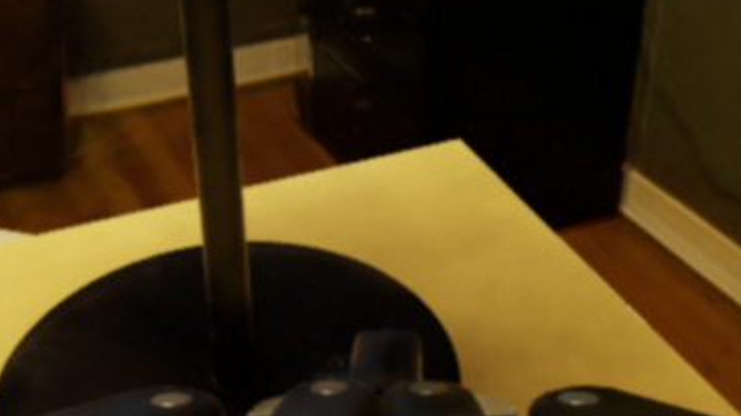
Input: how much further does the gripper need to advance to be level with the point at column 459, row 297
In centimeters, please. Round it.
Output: The point at column 459, row 297 is 18 centimeters ahead.
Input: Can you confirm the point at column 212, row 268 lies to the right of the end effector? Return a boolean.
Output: False
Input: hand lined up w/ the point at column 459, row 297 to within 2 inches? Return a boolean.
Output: True
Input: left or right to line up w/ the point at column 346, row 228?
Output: Left.
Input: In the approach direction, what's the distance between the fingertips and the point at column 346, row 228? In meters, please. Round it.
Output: 0.21 meters ahead.
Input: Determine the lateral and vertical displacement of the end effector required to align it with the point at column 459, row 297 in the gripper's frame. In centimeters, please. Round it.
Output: Shift 2 centimeters to the right and 2 centimeters down.
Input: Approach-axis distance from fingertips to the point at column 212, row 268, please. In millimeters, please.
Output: I'd say 76 millimeters.
